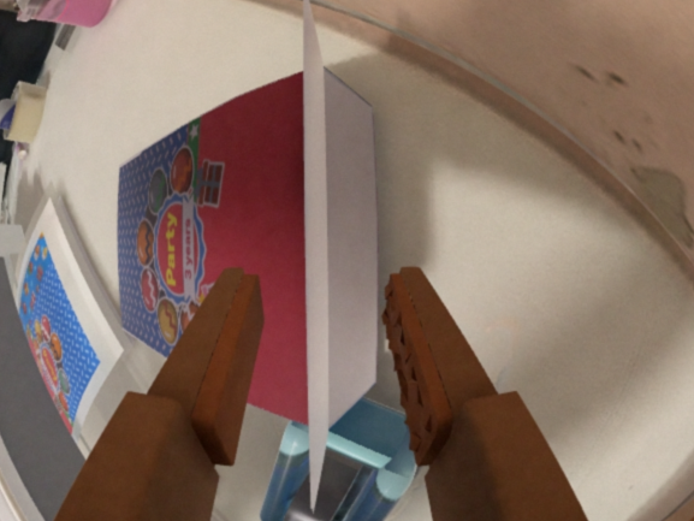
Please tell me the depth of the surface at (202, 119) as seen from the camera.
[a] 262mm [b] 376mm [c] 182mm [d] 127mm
d
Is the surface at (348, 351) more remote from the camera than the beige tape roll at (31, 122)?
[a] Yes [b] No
b
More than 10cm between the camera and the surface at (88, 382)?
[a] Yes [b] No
a
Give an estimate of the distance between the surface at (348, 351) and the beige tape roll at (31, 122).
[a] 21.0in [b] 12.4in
a
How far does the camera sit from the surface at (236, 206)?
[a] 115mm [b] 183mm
a
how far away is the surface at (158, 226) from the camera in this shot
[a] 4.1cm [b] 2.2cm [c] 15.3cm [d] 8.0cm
c
